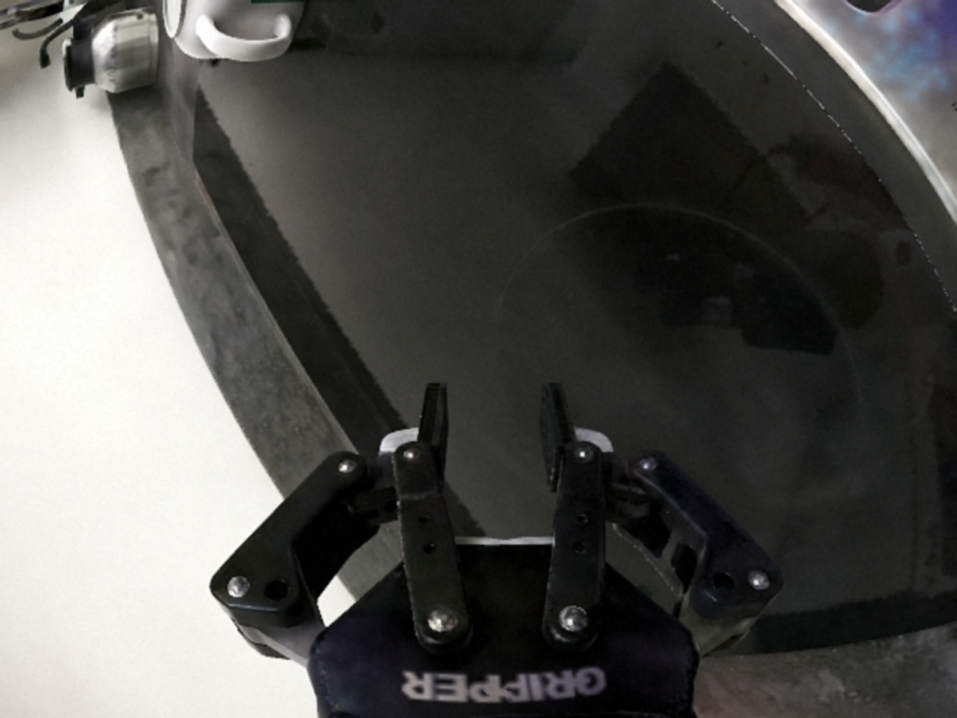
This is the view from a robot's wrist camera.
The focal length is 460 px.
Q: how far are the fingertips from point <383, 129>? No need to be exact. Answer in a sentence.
The distance from the fingertips to point <383, 129> is 0.19 m.
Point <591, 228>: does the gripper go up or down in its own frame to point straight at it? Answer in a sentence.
In the gripper's frame, the vertical direction toward point <591, 228> is up.
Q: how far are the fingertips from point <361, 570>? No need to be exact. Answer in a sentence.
The distance from the fingertips to point <361, 570> is 0.41 m.
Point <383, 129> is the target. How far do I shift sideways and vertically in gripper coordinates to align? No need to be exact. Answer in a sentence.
To line the gripper up with point <383, 129> in its own frame, it should move 0.06 m to the left and 0.10 m up.
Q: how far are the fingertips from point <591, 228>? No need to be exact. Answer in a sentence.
The distance from the fingertips to point <591, 228> is 0.09 m.
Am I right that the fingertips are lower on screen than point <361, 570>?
No.
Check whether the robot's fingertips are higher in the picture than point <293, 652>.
Yes.
